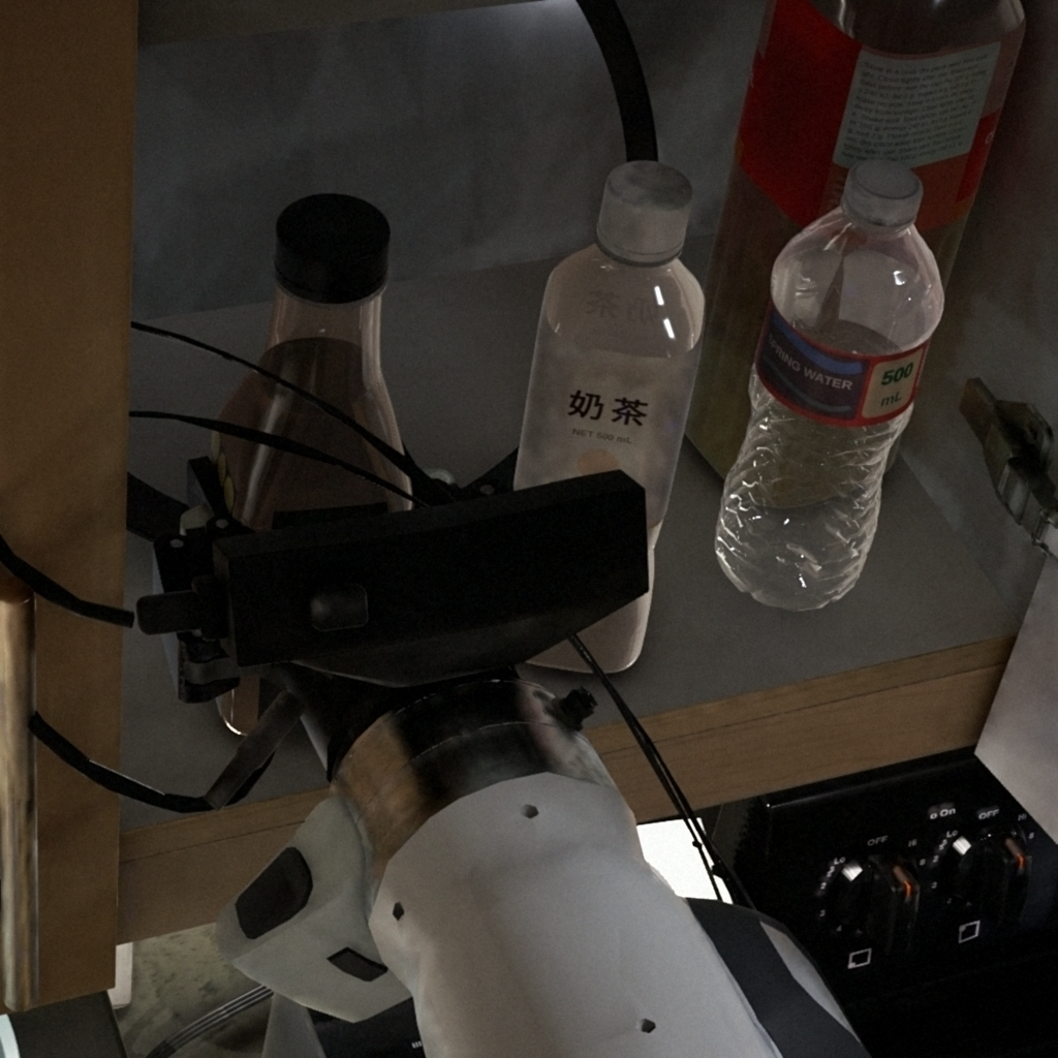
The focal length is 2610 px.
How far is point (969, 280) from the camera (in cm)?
107.1
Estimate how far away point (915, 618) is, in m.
1.077
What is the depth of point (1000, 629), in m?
1.078
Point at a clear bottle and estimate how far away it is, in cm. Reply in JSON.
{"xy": [809, 445], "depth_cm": 99.9}
